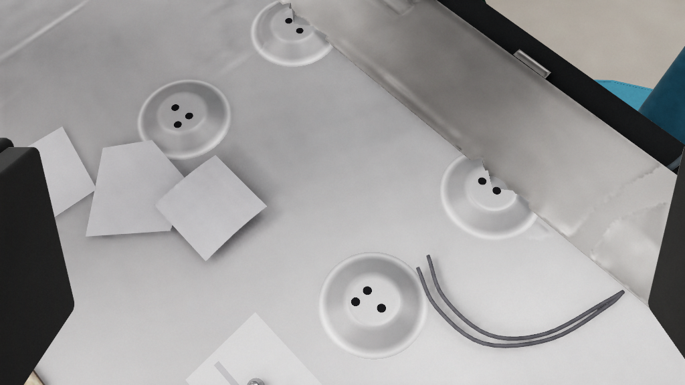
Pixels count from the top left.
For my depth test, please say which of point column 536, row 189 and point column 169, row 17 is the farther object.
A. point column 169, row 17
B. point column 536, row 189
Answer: A
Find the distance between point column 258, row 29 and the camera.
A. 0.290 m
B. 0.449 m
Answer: A
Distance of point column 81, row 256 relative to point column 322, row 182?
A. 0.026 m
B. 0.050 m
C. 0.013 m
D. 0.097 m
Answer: D
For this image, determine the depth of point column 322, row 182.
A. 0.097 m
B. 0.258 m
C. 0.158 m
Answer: B
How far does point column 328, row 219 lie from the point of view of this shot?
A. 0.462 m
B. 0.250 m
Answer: B
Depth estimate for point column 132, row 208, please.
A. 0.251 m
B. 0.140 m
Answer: A
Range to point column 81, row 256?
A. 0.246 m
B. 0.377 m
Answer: A
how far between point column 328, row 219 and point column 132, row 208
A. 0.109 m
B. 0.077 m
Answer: B
